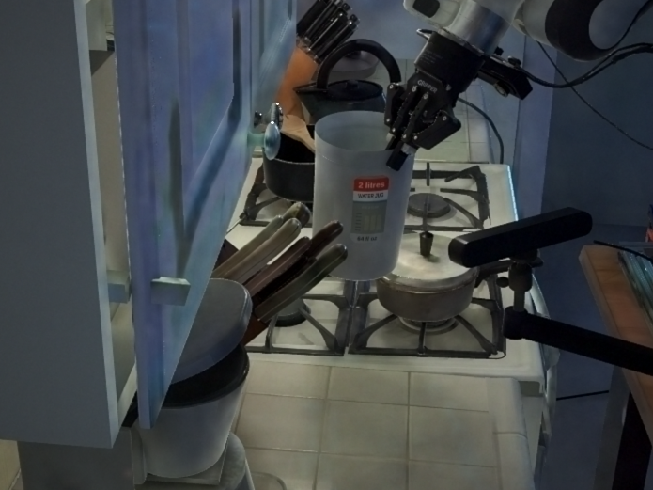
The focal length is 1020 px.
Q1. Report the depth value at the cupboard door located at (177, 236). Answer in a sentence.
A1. The camera is 0.60 m from the cupboard door located at (177, 236).

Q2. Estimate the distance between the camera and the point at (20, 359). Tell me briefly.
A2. About 0.55 m.

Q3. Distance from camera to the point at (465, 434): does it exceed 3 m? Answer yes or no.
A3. No

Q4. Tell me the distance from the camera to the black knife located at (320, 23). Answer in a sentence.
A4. It's 2.15 m away.

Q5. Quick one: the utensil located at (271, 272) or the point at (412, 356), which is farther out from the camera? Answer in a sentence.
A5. The farther one is the point at (412, 356).

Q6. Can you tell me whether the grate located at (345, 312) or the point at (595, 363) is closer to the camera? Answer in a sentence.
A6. It's the grate located at (345, 312).

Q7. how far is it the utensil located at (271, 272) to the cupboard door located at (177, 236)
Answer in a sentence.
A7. I'd say 0.63 m.

